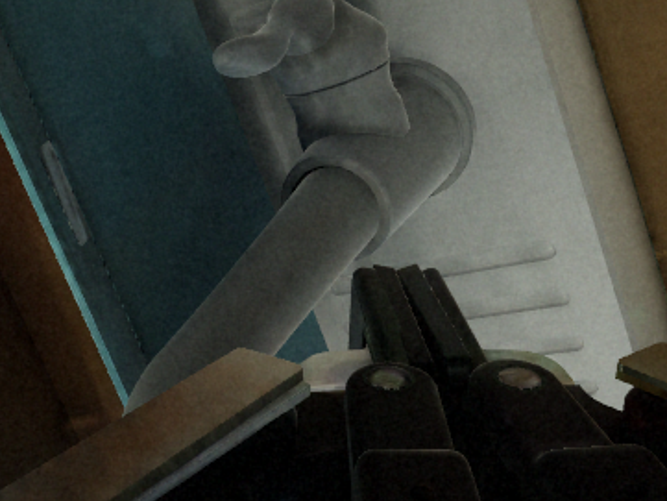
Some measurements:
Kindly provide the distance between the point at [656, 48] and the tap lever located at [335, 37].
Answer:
around 177 mm
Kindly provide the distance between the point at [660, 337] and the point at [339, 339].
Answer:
around 134 mm
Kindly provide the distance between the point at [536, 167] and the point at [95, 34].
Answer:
around 161 mm
